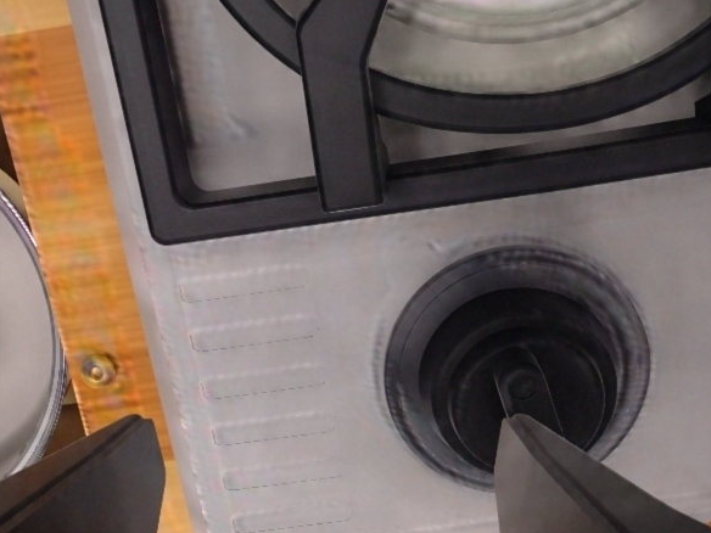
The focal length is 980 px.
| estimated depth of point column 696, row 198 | 171 millimeters |
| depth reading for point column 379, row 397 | 183 millimeters |
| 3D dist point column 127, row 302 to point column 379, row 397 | 52 millimeters |
